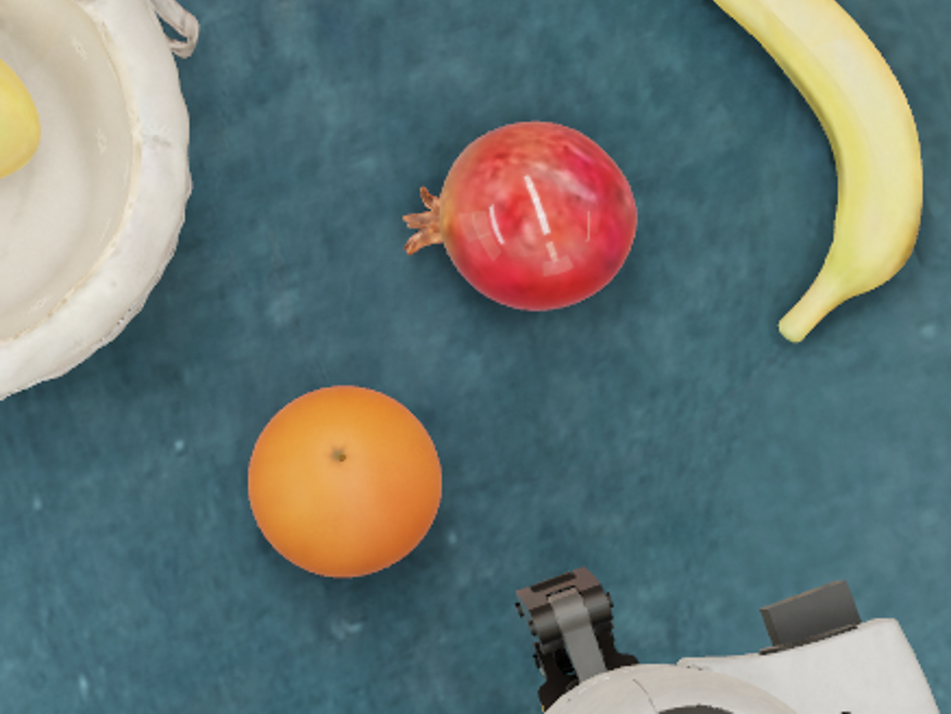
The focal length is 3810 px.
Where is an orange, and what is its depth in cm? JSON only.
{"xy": [375, 499], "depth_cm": 152.3}
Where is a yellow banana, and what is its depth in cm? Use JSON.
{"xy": [799, 22], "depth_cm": 159.0}
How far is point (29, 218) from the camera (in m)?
1.588
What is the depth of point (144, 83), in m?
1.482
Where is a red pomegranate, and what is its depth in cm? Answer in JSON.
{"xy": [560, 240], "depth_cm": 153.8}
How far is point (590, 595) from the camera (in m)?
1.188
